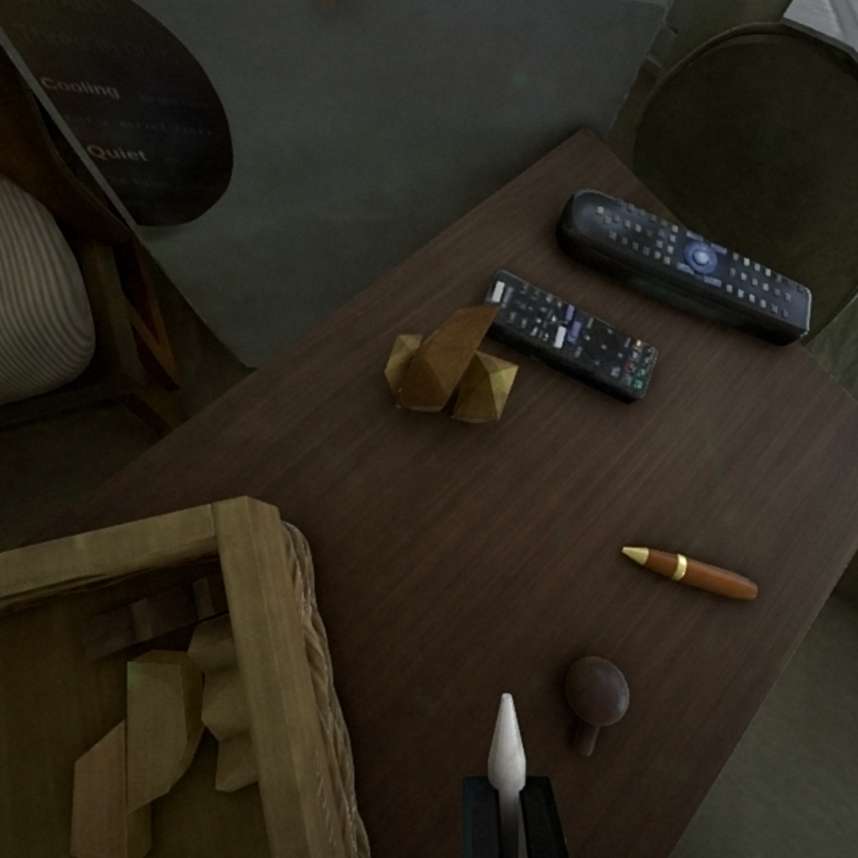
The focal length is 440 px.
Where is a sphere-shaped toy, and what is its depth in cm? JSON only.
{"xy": [601, 700], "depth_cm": 24.2}
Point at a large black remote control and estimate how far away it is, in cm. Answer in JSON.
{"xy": [618, 224], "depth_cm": 32.4}
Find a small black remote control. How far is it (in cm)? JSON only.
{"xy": [597, 364], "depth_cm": 30.3}
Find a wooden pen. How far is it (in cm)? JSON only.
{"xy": [702, 570], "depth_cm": 29.3}
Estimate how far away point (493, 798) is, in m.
0.089
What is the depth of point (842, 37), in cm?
26.5
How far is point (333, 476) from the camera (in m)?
0.272
